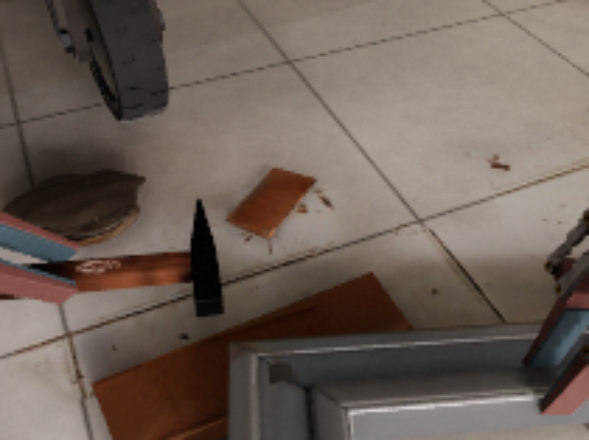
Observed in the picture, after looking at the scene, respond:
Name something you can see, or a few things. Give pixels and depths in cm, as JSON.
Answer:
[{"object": "hammer", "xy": [178, 267], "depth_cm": 43.8}, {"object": "small brown wood scrap", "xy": [253, 214], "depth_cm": 57.5}]

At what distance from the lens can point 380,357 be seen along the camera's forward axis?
41.0 centimetres

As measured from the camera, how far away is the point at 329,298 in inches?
18.94

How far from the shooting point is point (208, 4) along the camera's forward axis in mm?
894

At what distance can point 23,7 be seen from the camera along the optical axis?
35.47 inches

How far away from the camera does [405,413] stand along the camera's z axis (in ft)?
1.228

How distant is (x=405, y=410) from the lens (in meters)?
0.372

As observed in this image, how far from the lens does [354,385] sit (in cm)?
38.2

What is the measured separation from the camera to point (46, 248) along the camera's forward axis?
0.425 metres
